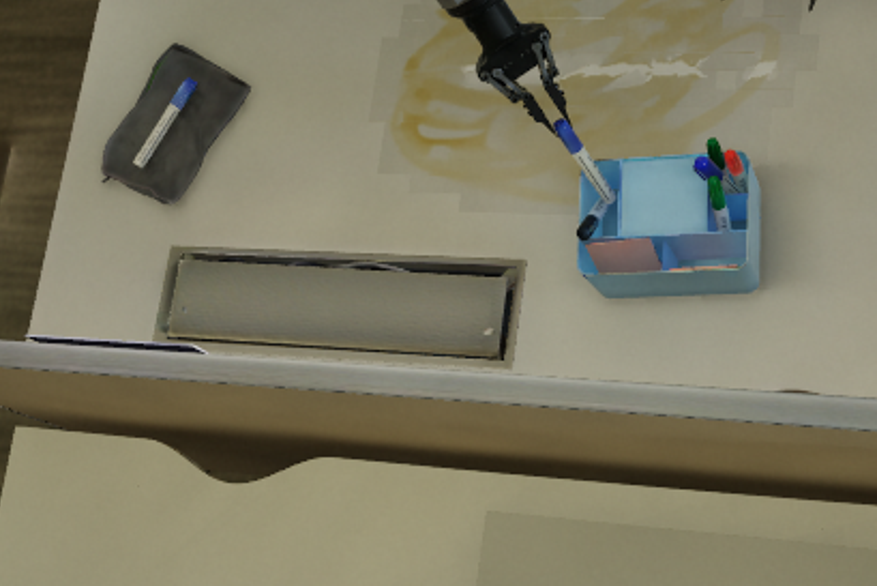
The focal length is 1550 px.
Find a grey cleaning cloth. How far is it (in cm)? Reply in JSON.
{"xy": [204, 114], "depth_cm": 210.8}
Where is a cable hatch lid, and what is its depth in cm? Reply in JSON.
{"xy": [357, 308], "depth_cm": 196.7}
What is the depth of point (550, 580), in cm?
181.2
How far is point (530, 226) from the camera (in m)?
1.92
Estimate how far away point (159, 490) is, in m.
2.00
